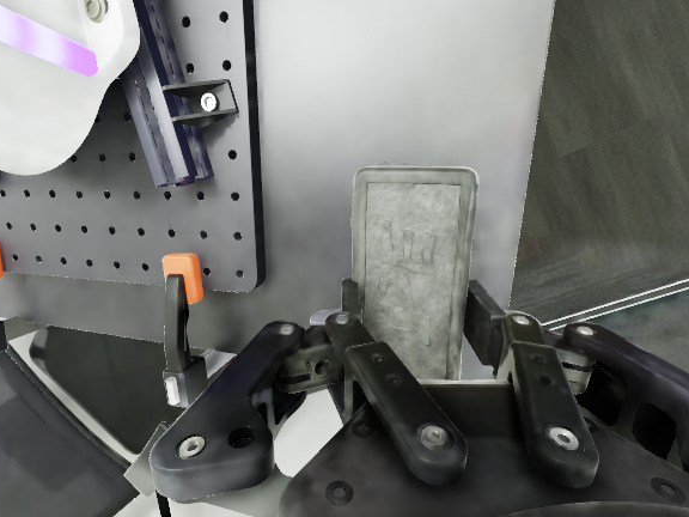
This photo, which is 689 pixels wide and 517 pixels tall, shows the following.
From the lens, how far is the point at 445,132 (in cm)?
20.3

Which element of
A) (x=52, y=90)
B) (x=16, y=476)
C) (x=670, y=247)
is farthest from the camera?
(x=670, y=247)

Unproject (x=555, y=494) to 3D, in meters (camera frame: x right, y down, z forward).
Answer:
(0.039, 0.044, 0.067)

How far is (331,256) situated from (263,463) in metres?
0.168

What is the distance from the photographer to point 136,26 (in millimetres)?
186

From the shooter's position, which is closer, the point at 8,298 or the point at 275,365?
the point at 275,365

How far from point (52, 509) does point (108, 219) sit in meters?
1.022

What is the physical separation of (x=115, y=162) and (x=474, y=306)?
0.813 feet

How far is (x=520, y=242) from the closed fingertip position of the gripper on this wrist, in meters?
1.064

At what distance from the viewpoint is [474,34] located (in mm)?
189

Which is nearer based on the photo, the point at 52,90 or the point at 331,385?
the point at 331,385

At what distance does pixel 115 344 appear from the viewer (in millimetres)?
973

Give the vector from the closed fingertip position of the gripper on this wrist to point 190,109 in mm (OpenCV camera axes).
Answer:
(-122, -108, 50)

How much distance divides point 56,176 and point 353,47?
9.07 inches

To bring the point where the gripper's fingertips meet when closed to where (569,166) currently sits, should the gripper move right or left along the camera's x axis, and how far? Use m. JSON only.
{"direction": "right", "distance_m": 0.610}

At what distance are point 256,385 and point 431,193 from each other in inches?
3.82

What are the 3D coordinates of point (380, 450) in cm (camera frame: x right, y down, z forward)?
(0.8, 4.0, 7.7)

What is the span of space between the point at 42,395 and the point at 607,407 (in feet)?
4.367

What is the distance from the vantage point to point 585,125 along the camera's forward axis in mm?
1001

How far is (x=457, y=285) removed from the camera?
14.9 centimetres

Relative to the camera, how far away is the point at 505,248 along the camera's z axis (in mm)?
207

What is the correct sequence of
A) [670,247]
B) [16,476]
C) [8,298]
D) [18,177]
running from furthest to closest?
[670,247] → [16,476] → [8,298] → [18,177]

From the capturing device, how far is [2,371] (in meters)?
0.984

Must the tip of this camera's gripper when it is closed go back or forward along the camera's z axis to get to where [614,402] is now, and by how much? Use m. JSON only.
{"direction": "back", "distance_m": 0.058}

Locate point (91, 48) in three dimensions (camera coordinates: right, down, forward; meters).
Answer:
(-0.128, -0.106, 0.185)

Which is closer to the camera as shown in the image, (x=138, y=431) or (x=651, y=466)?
(x=651, y=466)

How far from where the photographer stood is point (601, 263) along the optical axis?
106.1 cm
